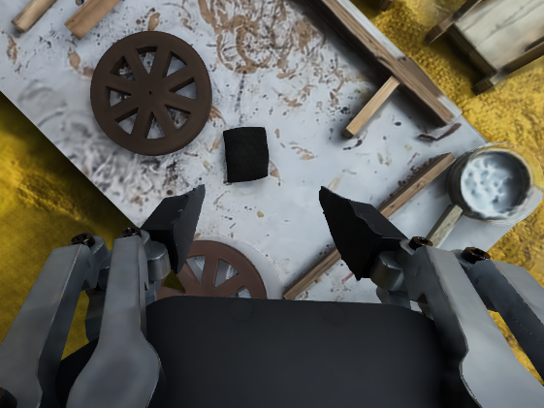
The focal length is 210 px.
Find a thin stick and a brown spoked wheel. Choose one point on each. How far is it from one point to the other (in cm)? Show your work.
Thin stick: pixel (433, 171), depth ≈ 21.3 cm
Brown spoked wheel: pixel (150, 101), depth ≈ 22.2 cm
Offset across the image ≈ 30.1 cm
Depth offset = 22.2 − 21.3 = 0.9 cm
Distance = √(offset across the image² + depth offset²) = √(30.1² + 0.9²) = 30.1 cm
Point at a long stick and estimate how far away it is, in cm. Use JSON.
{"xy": [364, 43], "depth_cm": 21.5}
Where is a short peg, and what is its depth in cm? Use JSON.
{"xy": [362, 114], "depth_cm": 21.4}
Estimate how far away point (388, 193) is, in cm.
22.5
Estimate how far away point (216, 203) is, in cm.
22.7
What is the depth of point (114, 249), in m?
0.051
